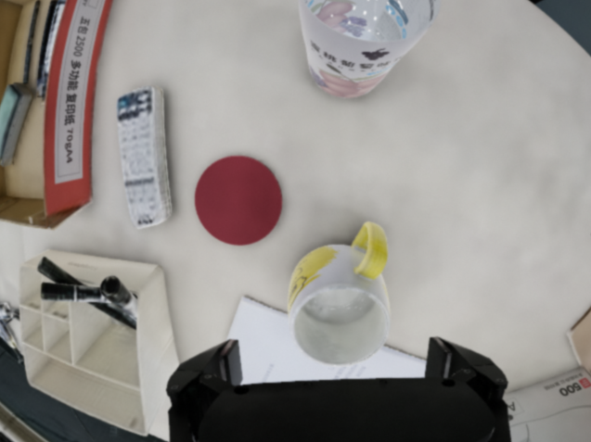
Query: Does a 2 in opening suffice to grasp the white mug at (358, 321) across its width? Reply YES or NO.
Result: NO.
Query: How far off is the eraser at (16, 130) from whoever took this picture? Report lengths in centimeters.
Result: 21.4 cm.
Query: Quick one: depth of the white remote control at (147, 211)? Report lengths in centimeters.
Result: 25.5 cm.
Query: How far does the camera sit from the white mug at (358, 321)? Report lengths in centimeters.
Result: 30.4 cm.
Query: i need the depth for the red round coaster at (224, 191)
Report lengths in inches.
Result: 10.7 in.
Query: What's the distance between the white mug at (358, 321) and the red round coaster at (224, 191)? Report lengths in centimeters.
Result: 19.2 cm.
